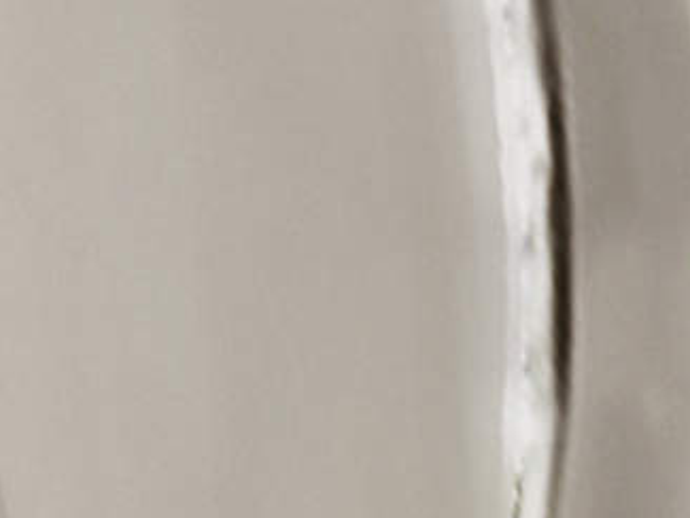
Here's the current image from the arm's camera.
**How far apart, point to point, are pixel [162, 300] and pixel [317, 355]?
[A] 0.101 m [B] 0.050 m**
[B]

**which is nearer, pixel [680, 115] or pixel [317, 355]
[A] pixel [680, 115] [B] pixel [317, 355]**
[A]

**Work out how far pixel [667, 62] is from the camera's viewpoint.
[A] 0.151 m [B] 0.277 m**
[A]

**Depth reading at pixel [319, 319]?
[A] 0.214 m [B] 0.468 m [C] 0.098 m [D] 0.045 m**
[A]

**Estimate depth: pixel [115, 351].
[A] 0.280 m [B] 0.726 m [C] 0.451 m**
[A]

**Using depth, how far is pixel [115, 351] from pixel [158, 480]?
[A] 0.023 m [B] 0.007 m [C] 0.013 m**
[A]

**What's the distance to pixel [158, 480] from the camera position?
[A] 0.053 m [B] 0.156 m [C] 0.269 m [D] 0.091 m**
[C]

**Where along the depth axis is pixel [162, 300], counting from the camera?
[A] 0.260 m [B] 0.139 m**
[A]

